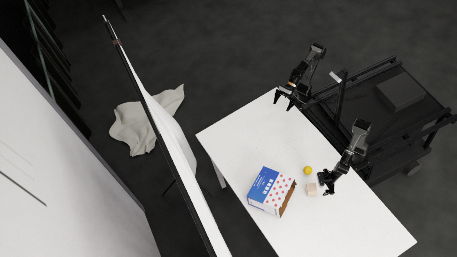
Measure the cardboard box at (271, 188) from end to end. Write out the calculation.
Actual size ≈ 25.2 cm
Endpoints: (262, 210), (279, 172)
Apparent size = √((279 − 262)² + (210 − 172)²) = 42 px
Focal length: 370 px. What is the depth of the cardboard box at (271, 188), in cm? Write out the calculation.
Depth = focal length × actual size / apparent size = 370 × 25.2 / 42 = 222.0 cm
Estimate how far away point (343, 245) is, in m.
2.151
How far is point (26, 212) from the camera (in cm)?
114.8
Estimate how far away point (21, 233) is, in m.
1.063
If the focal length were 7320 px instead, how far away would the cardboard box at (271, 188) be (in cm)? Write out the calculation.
Depth = focal length × actual size / apparent size = 7320 × 25.2 / 42 = 4392.0 cm
